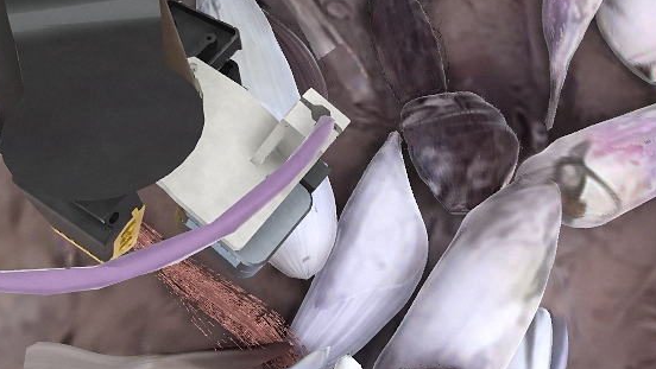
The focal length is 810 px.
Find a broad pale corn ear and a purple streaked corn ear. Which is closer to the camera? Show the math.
Broad pale corn ear: pixel (475, 333), depth ≈ 40.0 cm
Purple streaked corn ear: pixel (610, 172), depth ≈ 44.7 cm
Comparison: 40.0 < 44.7
Closer: broad pale corn ear
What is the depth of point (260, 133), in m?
0.318
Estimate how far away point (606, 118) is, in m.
0.519
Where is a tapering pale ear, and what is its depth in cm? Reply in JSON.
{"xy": [379, 241], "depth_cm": 45.3}
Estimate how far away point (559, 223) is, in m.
0.419
